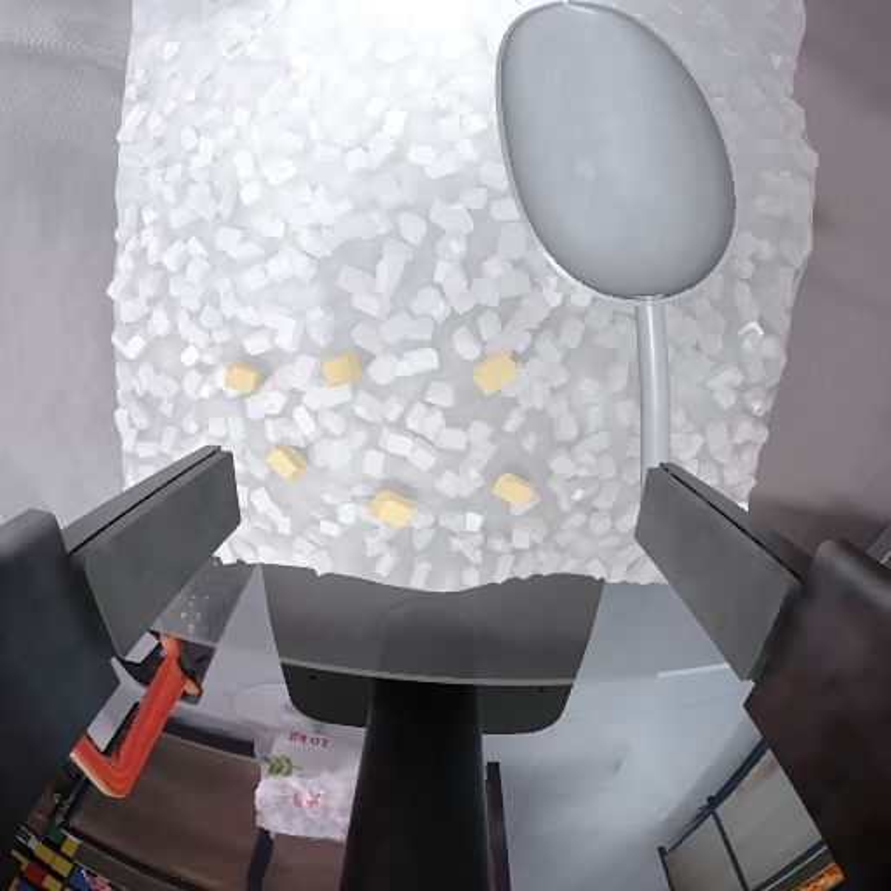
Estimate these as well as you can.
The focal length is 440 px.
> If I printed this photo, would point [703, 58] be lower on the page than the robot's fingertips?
no
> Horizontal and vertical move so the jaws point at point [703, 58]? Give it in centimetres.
right 12.3, up 17.7
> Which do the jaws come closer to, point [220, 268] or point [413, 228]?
point [413, 228]
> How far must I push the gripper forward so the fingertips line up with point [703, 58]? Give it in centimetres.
8.5
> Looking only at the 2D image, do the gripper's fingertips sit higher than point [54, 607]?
yes
